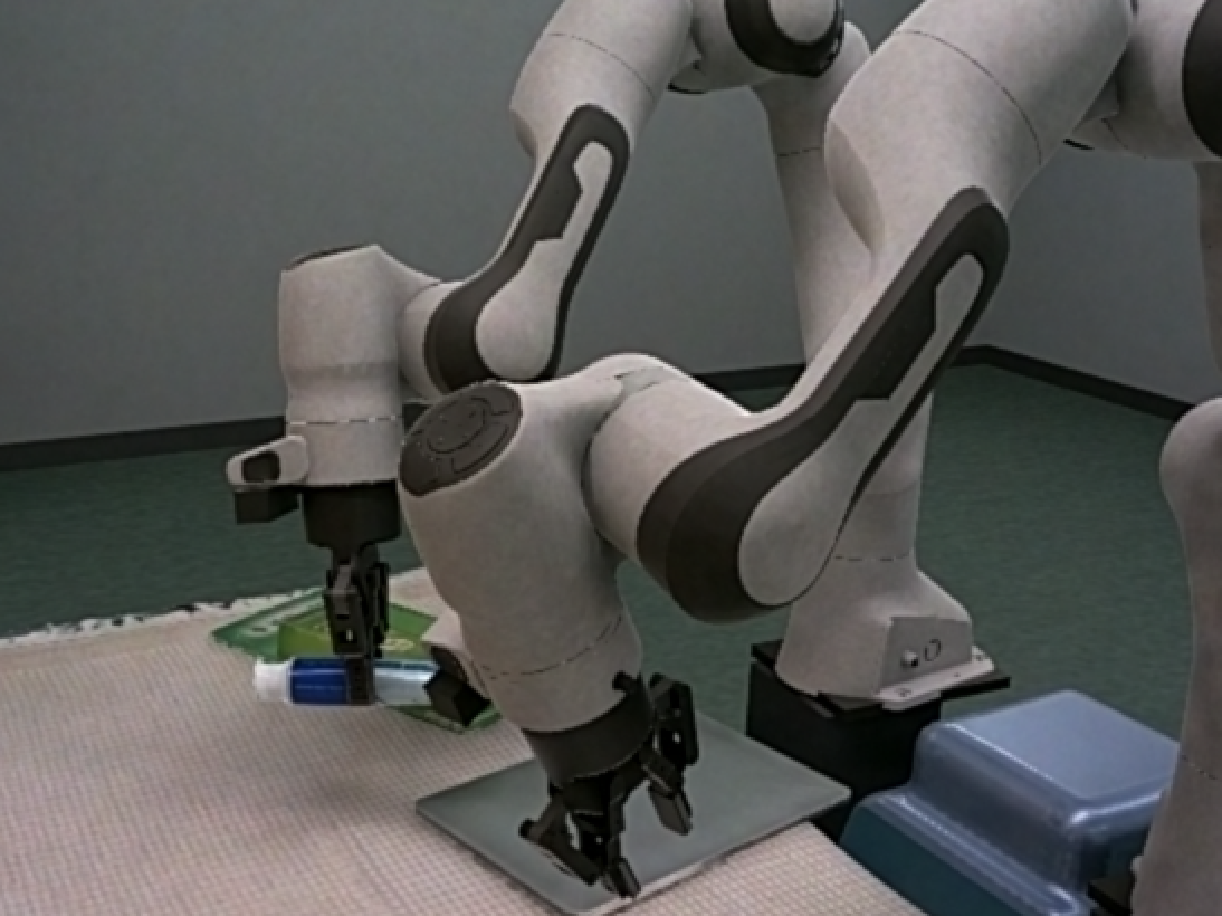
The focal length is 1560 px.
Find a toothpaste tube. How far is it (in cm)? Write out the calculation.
Pixel: (309, 678)
Opposite edges: (253, 682), (346, 682)
Size in the image = 346 - 253 = 93 px
Real size ≈ 7.4 cm
Depth = focal length * real size / size in the image = 1560 * 7.4 / 93 = 124.1 cm
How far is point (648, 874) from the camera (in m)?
1.18
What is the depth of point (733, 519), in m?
0.72
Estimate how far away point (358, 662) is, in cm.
119.6
